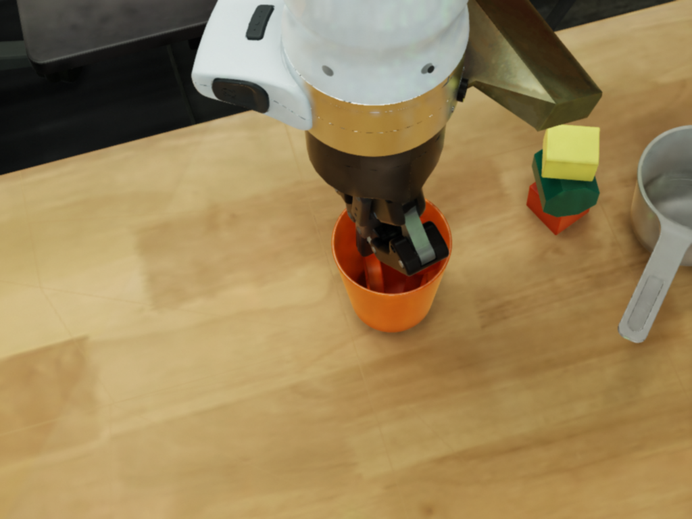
Input: Please identify which of the surface at (227,30) and the yellow cube @ (582,150) is nearest the camera.
Output: the surface at (227,30)
Input: camera to the green octagonal block @ (560,196) distance pls
Output: 775 mm
Input: What is the distance between the camera and the surface at (90,464)?
Output: 763 mm
Input: For this image, determine the depth of the surface at (213,169).
Output: 862 mm
Input: What's the 3D distance the surface at (472,508) to the green octagonal block @ (560,196)?
Output: 214 mm
Input: What is the distance between the camera and the surface at (672,447)?
Output: 755 mm
Input: please estimate depth for the surface at (584,149)
Output: 750 mm
